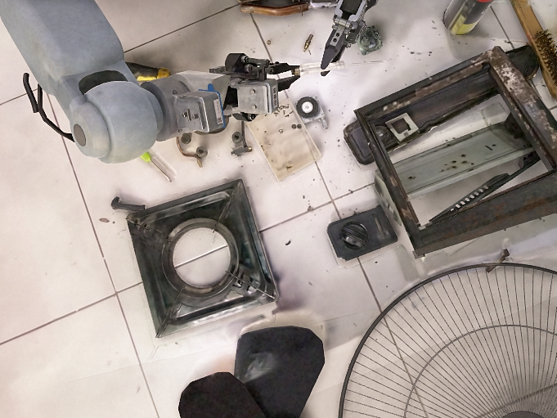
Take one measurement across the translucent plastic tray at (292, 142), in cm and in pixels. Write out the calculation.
True size ≈ 8.9 cm
Opposite edges: (262, 152), (305, 127)
Size in pixels = sqrt((305 - 262)^2 + (152 - 127)^2) = 50 px
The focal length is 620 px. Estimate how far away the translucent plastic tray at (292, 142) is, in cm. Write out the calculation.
Depth = focal length * true size / size in pixels = 620 * 8.9 / 50 = 110.4 cm
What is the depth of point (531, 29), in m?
1.107
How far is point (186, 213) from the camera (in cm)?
111.1
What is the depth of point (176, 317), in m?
1.073
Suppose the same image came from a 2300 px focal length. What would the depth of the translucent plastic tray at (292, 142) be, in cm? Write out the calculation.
Depth = focal length * true size / size in pixels = 2300 * 8.9 / 50 = 409.4 cm
